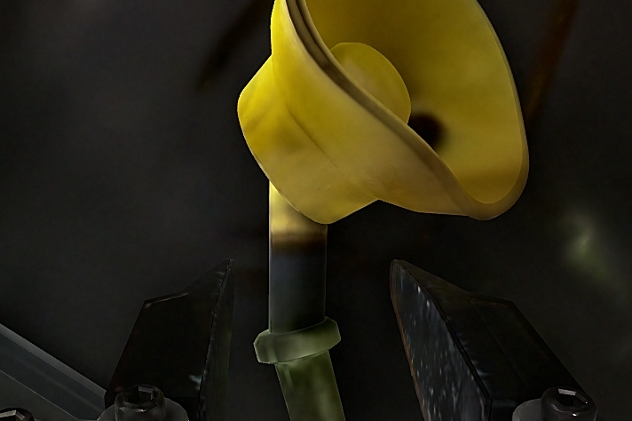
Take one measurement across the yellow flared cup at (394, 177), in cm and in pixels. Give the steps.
Real size: about 4.9 cm
Edge pixels: (270, 186), (528, 169)
Size in the image = sqrt((528 - 270)^2 + (186 - 169)^2) = 259 px
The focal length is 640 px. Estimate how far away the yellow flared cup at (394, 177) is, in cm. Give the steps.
Depth = focal length * real size / size in the image = 640 * 4.9 / 259 = 12.1 cm
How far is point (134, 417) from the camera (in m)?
0.07
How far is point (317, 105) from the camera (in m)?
0.10
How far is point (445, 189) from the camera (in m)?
0.10
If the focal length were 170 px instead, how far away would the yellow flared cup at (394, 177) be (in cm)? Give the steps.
Depth = focal length * real size / size in the image = 170 * 4.9 / 259 = 3.2 cm
